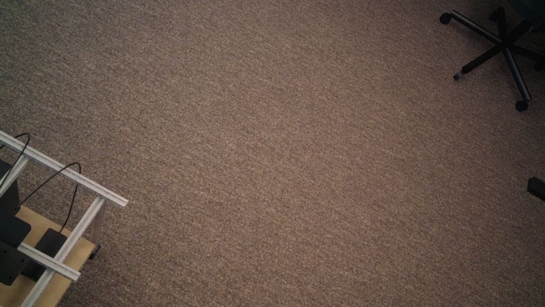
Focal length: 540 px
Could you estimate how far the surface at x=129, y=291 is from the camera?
Around 5.5 ft.
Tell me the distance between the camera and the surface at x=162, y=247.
About 5.8 ft from the camera.
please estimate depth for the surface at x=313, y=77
It's roughly 7.7 ft from the lens.
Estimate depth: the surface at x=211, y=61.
Around 7.2 ft.
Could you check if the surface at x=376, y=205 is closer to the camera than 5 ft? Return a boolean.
false
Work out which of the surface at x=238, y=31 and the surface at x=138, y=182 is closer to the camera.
I'd say the surface at x=138, y=182.
